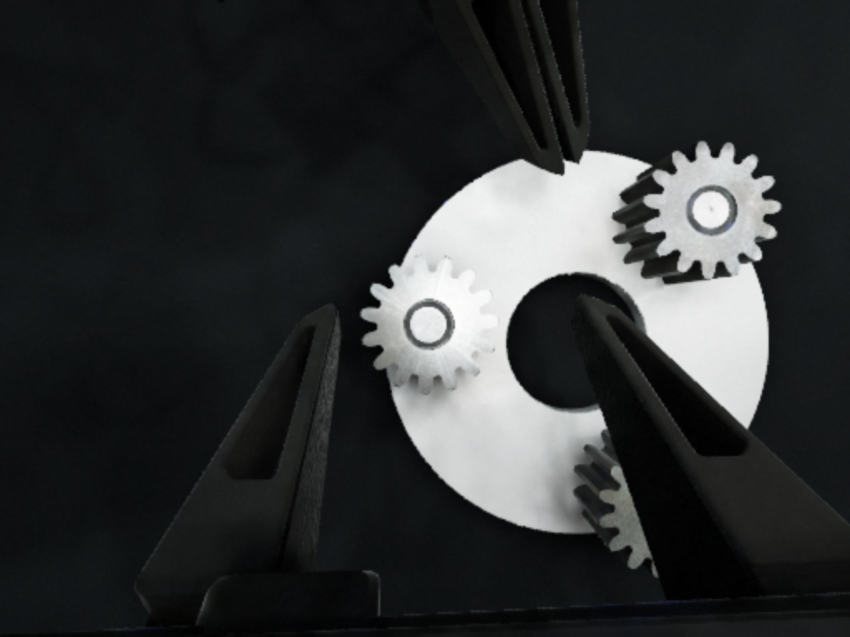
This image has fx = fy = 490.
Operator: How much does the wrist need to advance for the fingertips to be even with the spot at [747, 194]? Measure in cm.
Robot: 4.0 centimeters.
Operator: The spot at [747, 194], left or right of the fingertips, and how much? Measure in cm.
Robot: 9.1 centimeters to the right.
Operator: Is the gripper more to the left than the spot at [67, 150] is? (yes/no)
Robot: No.
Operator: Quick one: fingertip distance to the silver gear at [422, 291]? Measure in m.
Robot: 0.027 meters.
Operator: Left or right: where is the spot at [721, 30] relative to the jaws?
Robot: Right.
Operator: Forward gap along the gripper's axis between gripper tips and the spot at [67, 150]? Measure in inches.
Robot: 3.5 inches.
